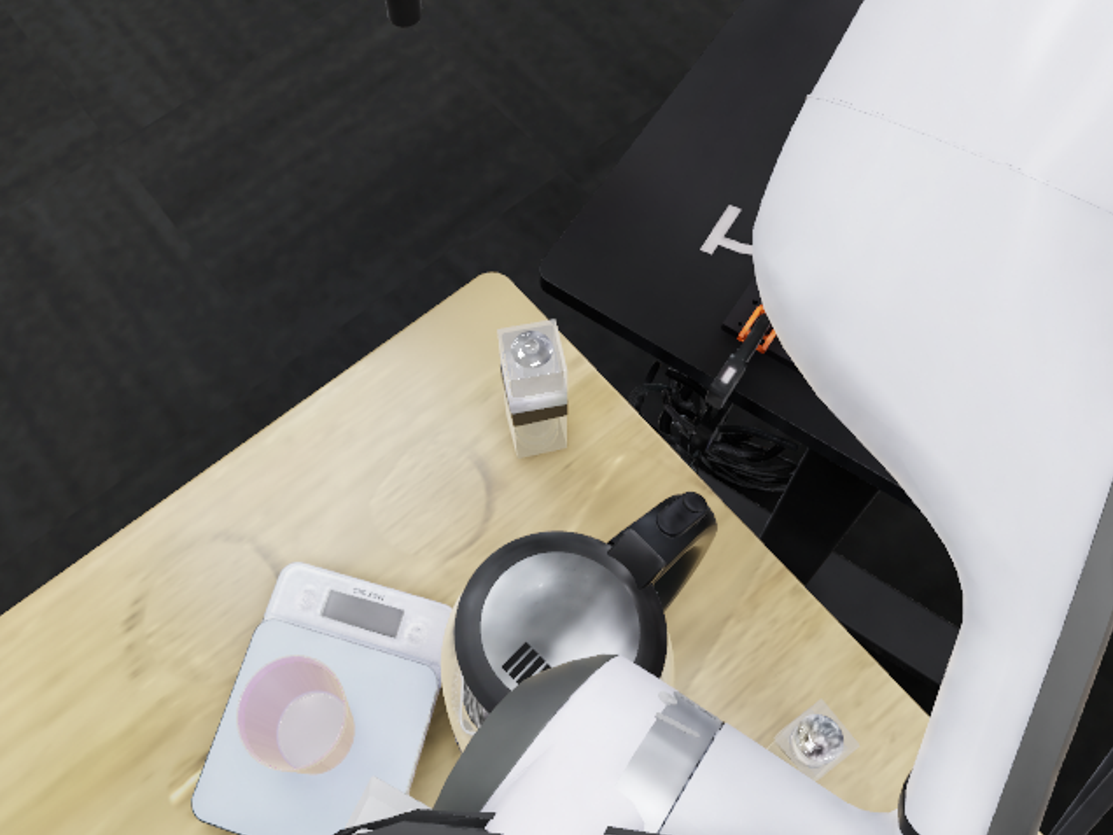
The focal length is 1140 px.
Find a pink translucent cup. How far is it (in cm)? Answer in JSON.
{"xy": [321, 727], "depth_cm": 83.7}
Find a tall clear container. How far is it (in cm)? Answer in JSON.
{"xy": [541, 363], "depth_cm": 82.6}
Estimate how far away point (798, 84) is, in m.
1.14
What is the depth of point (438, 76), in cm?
219.6
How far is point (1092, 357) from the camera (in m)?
0.32
